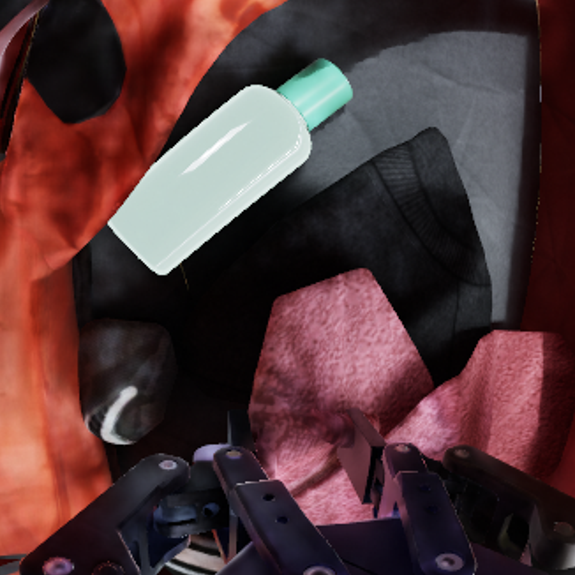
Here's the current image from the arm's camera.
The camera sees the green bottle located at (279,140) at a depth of 6.7 inches.
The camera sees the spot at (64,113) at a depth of 4.9 inches.
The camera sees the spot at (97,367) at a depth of 7.2 inches.
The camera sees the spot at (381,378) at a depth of 6.9 inches.
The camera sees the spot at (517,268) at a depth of 9.9 inches.
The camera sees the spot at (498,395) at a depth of 8.2 inches.
